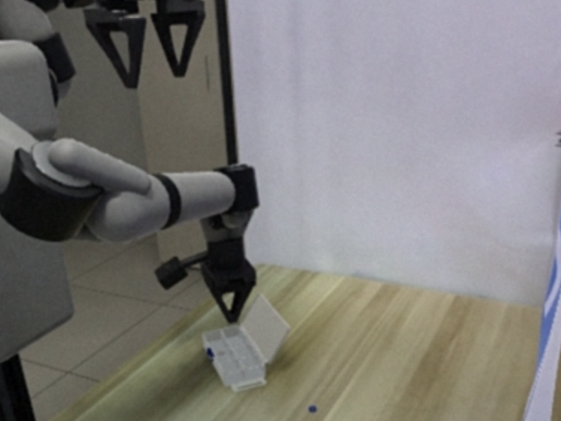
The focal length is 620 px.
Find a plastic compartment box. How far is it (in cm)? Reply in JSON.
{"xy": [224, 348], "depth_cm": 100.0}
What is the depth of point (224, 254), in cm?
92.4
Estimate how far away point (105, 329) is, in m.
2.632
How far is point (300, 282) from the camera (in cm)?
122.2
